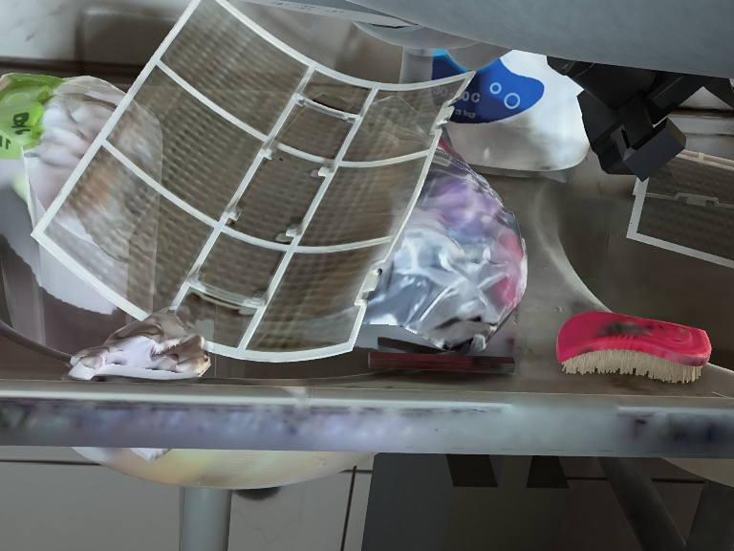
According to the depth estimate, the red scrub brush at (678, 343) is 0.98 metres from the camera.
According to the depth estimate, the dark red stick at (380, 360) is 0.96 metres from the camera.
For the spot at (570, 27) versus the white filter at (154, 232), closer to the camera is the spot at (570, 27).
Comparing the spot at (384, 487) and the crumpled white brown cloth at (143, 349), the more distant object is the spot at (384, 487).
